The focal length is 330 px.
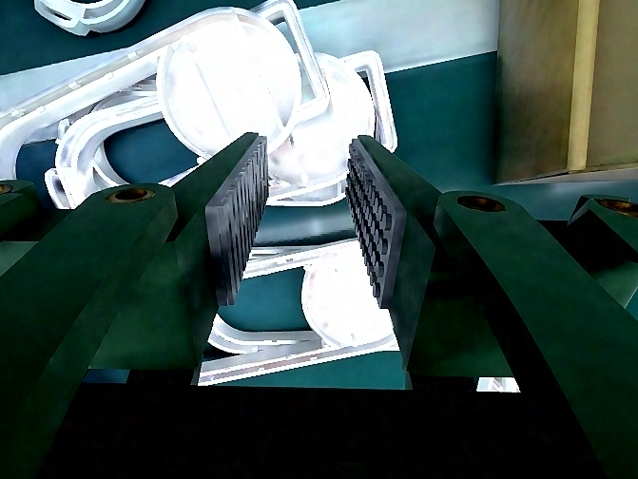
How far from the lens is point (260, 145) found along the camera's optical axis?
10.1 centimetres

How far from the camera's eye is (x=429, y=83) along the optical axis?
0.185 m

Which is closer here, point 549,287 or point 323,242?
point 549,287

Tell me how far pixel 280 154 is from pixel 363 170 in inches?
3.70

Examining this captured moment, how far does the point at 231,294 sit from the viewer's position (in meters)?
0.065

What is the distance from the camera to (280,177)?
170 mm

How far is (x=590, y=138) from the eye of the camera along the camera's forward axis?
144 millimetres

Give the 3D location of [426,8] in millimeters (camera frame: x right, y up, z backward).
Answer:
(57, 124, -180)

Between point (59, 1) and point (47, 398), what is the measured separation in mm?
229

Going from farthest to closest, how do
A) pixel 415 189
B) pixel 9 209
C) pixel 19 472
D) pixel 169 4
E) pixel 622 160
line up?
pixel 169 4 > pixel 622 160 > pixel 415 189 > pixel 9 209 > pixel 19 472

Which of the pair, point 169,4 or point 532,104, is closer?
point 532,104

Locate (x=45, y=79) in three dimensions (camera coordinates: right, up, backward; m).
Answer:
(-0.155, 0.090, -0.181)

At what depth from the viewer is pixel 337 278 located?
0.567 ft

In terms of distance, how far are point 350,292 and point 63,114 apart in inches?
6.62

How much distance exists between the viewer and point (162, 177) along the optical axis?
18.9 cm

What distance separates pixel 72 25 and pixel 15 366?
0.707ft

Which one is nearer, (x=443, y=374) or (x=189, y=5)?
(x=443, y=374)

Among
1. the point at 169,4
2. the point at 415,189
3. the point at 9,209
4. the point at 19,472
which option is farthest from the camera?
the point at 169,4

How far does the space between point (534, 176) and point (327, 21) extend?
0.133 metres

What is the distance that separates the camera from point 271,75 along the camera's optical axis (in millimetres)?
150

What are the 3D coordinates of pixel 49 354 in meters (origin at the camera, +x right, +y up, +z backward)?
(-0.017, -0.007, -0.020)

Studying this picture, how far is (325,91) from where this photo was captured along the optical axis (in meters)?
0.144

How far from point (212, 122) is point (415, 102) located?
4.37 inches
